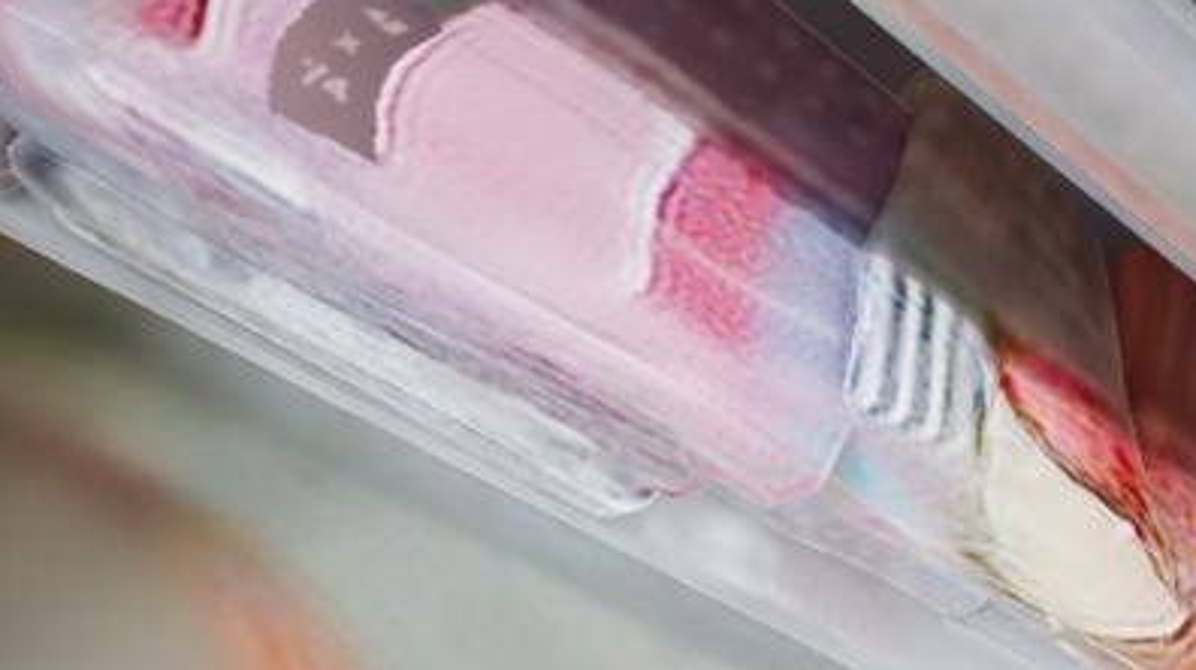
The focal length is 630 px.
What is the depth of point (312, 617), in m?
0.414
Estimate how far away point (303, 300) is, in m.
0.270
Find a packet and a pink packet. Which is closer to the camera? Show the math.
Packet: pixel (980, 421), depth ~ 31.4 cm
Pink packet: pixel (641, 140), depth ~ 27.8 cm
Compare the depths: 27.8 < 31.4
Answer: pink packet
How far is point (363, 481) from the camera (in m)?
0.448
